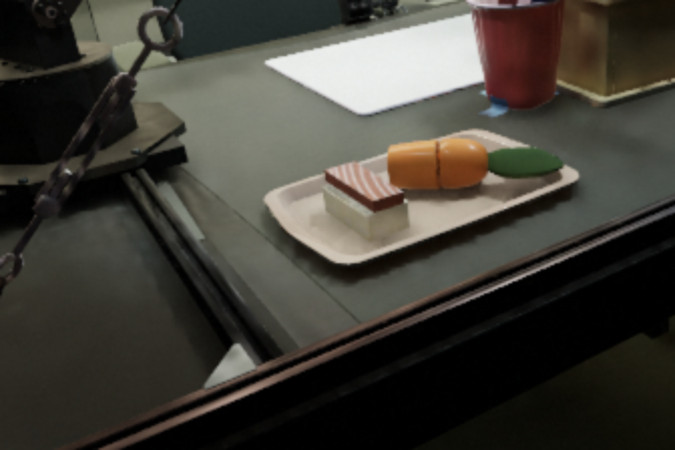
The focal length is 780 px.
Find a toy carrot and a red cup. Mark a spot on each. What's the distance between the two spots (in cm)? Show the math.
Toy carrot: at (523, 161), depth ≈ 60.3 cm
Red cup: at (511, 55), depth ≈ 74.2 cm
Difference across the image ≈ 11.1 cm
Depth difference = 74.2 - 60.3 = 13.9 cm
Straight-line distance = sqrt(difference across the image^2 + depth difference^2) = sqrt(11.1^2 + 13.9^2) = 17.8 cm
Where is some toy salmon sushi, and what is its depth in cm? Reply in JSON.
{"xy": [364, 185], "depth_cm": 56.9}
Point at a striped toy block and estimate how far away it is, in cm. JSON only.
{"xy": [350, 207], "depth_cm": 56.7}
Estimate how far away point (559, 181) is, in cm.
60.1
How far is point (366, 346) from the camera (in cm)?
42.3
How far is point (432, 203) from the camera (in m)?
0.603
